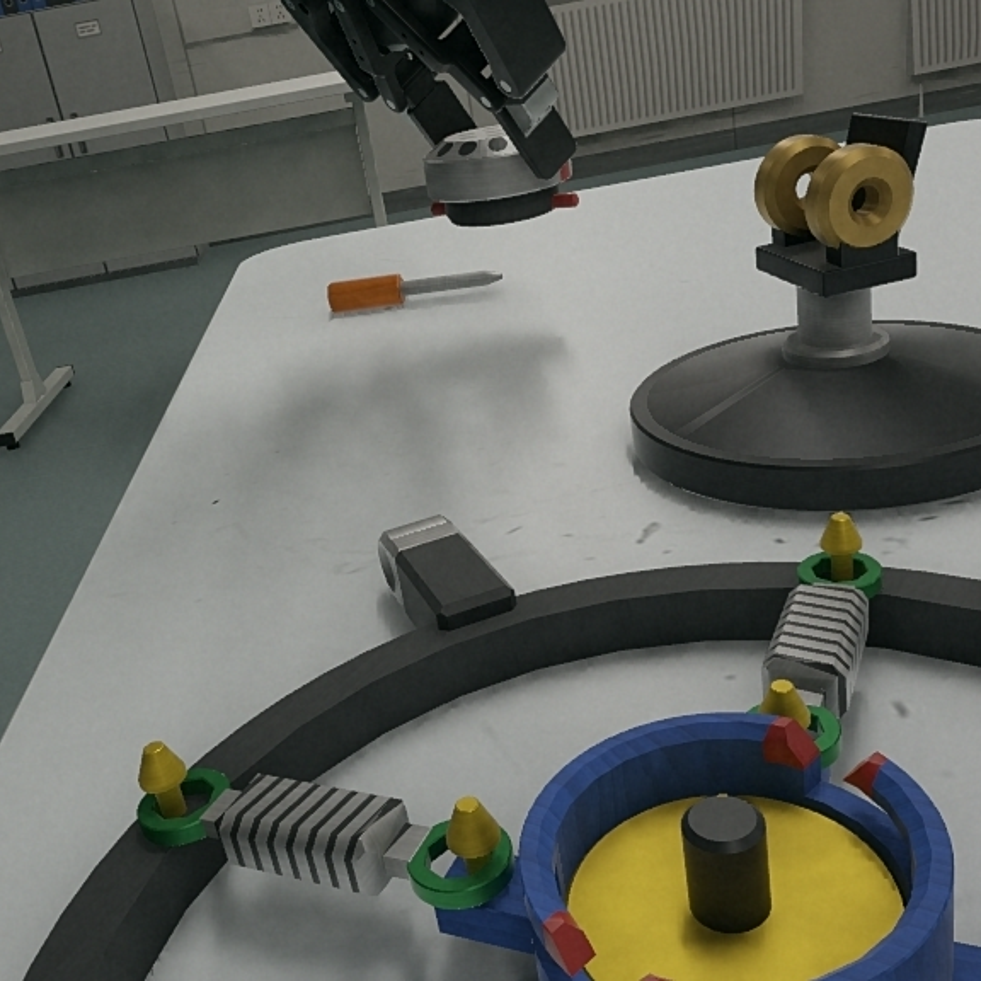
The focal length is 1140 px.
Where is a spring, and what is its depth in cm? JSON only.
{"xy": [351, 850], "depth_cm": 19.0}
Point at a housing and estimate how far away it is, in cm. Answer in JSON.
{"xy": [755, 762], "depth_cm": 18.7}
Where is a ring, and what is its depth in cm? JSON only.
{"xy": [513, 634], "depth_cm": 26.3}
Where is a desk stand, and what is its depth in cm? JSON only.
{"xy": [930, 431], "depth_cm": 31.4}
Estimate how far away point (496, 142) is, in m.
0.463
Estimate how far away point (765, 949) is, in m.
0.160
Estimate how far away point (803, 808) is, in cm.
18.4
